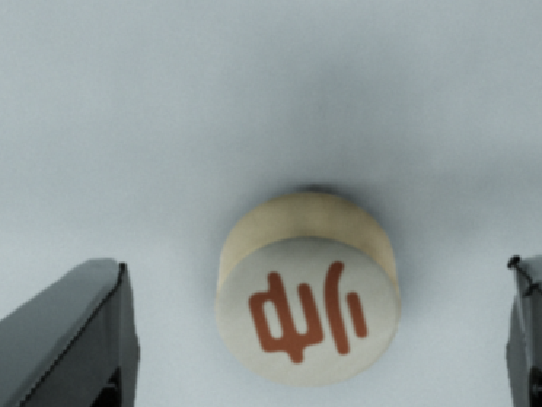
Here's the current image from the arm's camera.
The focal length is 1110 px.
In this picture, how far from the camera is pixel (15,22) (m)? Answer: 0.141 meters.
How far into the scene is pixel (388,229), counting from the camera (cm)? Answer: 15.5 centimeters.
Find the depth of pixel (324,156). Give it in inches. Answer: 5.9 inches.
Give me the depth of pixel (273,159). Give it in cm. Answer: 15.0 centimeters.
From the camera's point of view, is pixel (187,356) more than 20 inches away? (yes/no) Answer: No.
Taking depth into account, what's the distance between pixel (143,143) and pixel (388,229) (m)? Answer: 0.036 meters.
